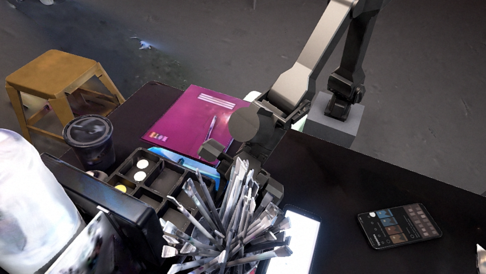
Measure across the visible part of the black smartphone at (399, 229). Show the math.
Actual span ≈ 8.0 cm
Edge pixels: (395, 207), (403, 244)
Span in the image = √((403 - 395)² + (244 - 207)²) = 38 px
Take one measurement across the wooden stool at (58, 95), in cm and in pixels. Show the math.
Actual span ≈ 51.0 cm
Edge pixels: (19, 123), (101, 65)
Span in the image = √((101 - 19)² + (123 - 65)²) = 100 px
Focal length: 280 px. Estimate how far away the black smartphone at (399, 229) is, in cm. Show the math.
Distance from the camera = focal length × actual span / span in the image = 280 × 8.0 / 38 = 58.9 cm
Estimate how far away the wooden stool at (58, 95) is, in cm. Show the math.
Distance from the camera = focal length × actual span / span in the image = 280 × 51.0 / 100 = 142.8 cm
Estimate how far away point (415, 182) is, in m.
0.652
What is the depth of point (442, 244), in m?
0.555
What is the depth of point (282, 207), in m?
0.591
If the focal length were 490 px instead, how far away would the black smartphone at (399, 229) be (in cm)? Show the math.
Distance from the camera = focal length × actual span / span in the image = 490 × 8.0 / 38 = 103.2 cm
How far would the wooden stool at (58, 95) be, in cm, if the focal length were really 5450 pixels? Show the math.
Distance from the camera = focal length × actual span / span in the image = 5450 × 51.0 / 100 = 2779.5 cm
